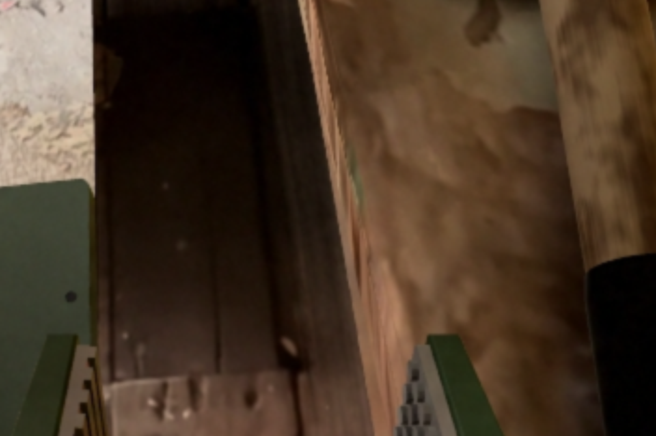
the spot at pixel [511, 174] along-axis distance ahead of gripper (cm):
13
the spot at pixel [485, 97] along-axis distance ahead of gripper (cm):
16
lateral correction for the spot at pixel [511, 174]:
right
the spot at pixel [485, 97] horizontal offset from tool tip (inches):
3 right
